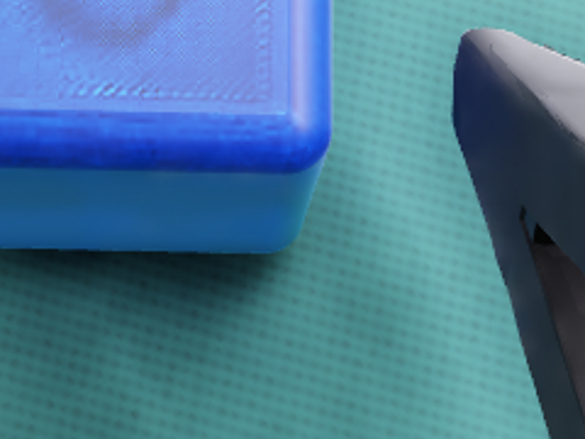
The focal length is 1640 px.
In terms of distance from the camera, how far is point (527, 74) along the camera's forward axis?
0.144 meters

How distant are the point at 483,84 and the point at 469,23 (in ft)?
0.116

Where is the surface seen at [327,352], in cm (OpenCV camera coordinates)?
(0.4, 1.4, 17.8)

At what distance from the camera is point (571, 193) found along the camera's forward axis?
13.1 centimetres

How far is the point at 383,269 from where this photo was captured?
181 mm

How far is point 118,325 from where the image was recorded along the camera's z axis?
0.177m

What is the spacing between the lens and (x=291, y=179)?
0.146 meters

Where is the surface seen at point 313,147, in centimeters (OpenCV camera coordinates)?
(0.2, -0.6, 14.2)

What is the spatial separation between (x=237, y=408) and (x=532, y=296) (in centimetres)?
4.3

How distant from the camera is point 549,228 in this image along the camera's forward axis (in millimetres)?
138

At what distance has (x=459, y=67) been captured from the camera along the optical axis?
162 millimetres

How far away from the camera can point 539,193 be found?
14.0 cm

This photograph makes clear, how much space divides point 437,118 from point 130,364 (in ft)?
0.145

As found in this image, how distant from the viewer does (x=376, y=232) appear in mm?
181

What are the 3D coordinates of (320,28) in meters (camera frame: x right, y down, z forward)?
(0.002, -0.017, 0.145)

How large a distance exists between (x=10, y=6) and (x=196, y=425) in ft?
0.179
